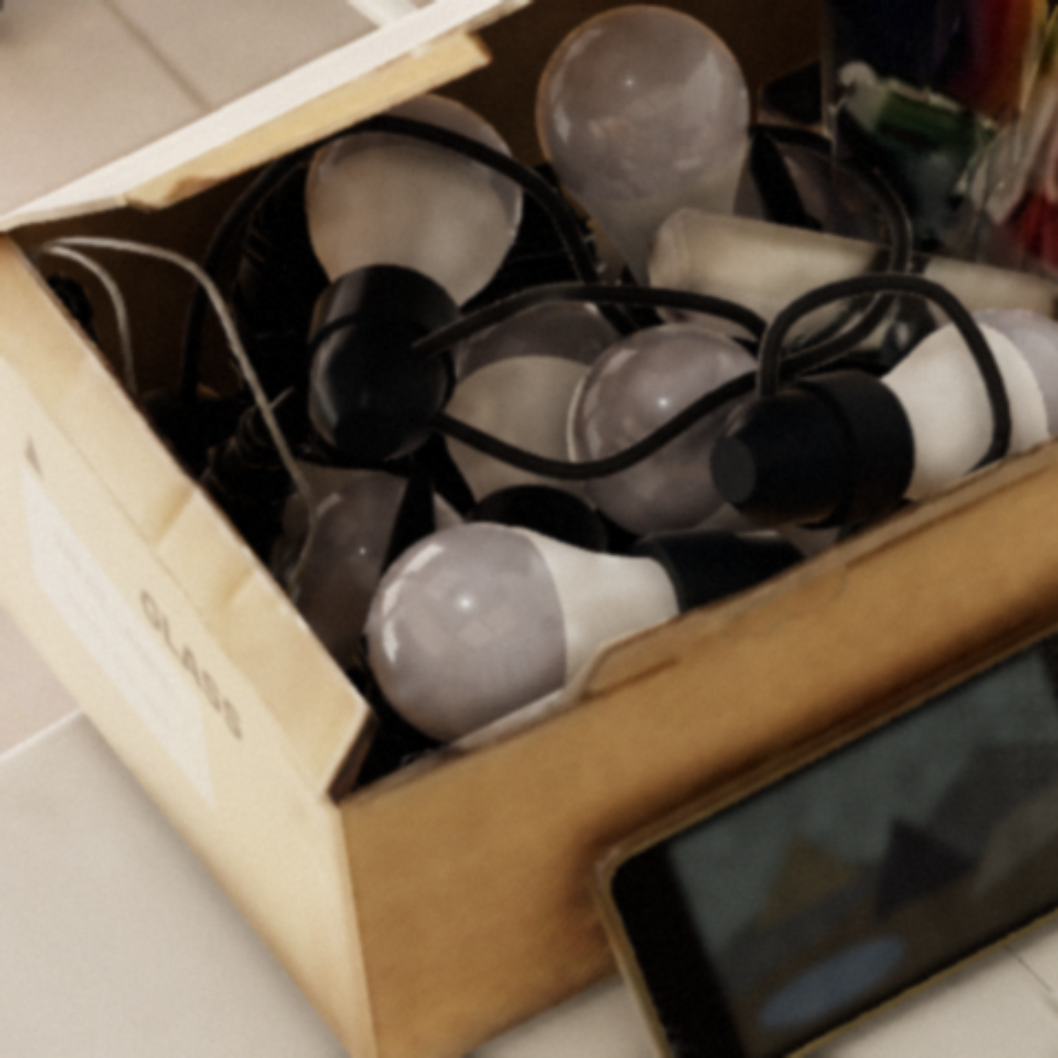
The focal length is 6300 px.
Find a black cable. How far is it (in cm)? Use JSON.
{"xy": [499, 446], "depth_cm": 166.6}
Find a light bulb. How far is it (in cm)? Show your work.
Location: (638, 73)
Edge pixels: (562, 185), (744, 80)
Span in pixels = sqrt((744 - 562)^2 + (185 - 80)^2) = 210 px
True span: about 5.8 cm
Depth = focal length * true span / span in pixels = 6300 * 5.8 / 210 = 174.0 cm
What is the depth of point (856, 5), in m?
1.799
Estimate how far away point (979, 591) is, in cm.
171.0
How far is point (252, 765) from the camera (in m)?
1.665
